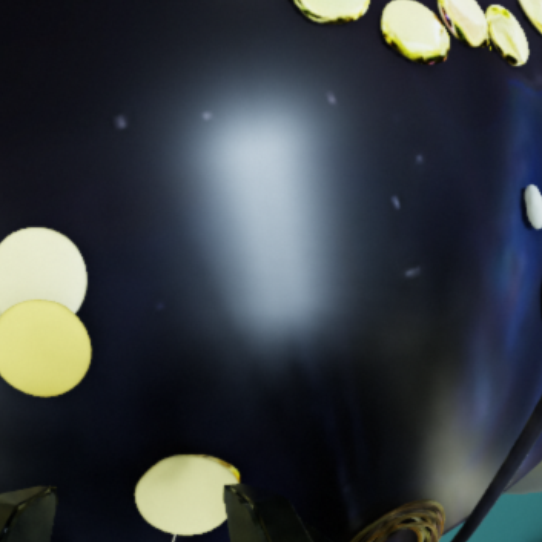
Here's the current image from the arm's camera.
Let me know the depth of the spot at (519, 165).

roughly 17.8 cm

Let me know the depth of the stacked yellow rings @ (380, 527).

roughly 15.6 cm

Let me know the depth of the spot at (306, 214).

roughly 14.4 cm

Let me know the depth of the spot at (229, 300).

roughly 13.7 cm

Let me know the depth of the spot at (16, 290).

roughly 11.4 cm

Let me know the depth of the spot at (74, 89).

roughly 11.9 cm

